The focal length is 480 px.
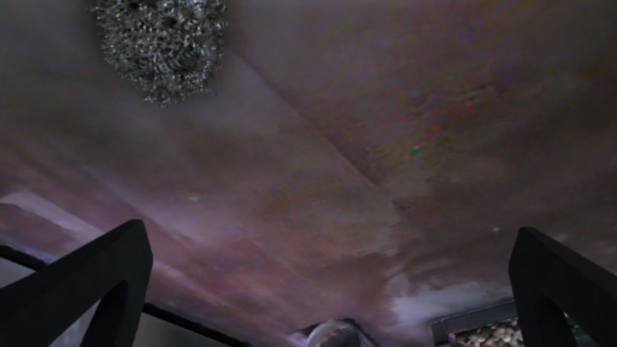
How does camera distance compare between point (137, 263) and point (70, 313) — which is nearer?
point (70, 313)

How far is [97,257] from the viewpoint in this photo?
94mm

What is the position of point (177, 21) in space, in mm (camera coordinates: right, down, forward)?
(-52, -60, 189)

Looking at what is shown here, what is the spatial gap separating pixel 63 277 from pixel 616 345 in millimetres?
92

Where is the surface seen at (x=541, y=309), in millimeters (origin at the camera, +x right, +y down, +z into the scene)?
(50, 29, 103)

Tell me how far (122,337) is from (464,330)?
433 mm

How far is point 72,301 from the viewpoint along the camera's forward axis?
0.283 feet

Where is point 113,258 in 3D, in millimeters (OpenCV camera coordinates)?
(-41, 18, 100)

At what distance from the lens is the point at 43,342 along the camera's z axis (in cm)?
7.9

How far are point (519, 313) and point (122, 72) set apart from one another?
183 millimetres

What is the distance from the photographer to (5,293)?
0.078m

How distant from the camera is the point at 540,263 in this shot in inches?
3.96

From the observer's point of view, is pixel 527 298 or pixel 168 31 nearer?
pixel 527 298

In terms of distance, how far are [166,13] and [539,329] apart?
0.162 metres

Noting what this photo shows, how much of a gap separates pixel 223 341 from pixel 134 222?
0.447 m

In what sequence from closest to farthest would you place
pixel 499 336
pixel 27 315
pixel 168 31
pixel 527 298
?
pixel 27 315, pixel 527 298, pixel 168 31, pixel 499 336

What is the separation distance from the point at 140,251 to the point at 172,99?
124mm

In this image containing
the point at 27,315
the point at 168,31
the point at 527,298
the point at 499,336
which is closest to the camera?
the point at 27,315

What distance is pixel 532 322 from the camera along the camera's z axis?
104 millimetres

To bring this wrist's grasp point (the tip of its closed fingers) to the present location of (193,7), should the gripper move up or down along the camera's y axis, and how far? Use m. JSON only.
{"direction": "up", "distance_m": 0.081}

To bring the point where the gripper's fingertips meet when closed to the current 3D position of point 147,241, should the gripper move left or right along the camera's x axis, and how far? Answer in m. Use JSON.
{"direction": "left", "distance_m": 0.045}

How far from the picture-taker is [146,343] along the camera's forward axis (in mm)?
413

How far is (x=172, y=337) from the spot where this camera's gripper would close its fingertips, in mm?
370

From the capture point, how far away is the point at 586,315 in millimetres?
84

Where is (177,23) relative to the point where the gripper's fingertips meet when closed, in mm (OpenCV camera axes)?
(-57, -76, 72)

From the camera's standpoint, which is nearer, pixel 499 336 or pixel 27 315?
pixel 27 315

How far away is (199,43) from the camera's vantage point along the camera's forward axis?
0.199 meters
